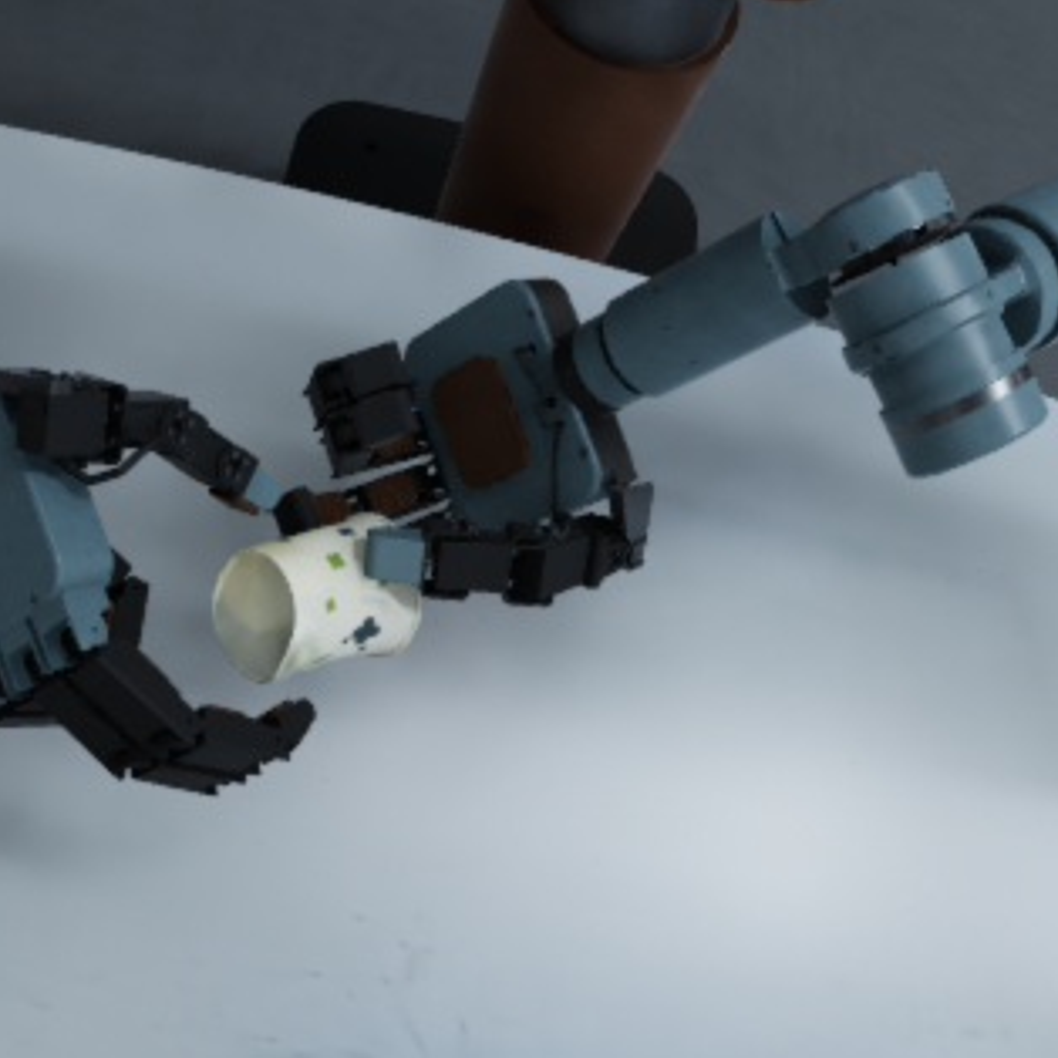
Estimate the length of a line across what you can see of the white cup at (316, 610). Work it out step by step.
Physical size ≈ 5.7 cm
Edge pixels: (293, 535), (332, 659)
Size in the image = √((332 - 293)² + (659 - 535)²) = 130 px
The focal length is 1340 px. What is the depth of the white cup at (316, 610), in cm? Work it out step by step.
Distance = focal length · physical size / size in the image = 1340 · 5.7 / 130 = 58.8 cm
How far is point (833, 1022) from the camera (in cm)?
78.7
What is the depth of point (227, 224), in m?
0.888
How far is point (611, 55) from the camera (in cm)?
83.0
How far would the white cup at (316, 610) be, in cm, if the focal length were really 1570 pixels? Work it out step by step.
Distance = focal length · physical size / size in the image = 1570 · 5.7 / 130 = 68.8 cm
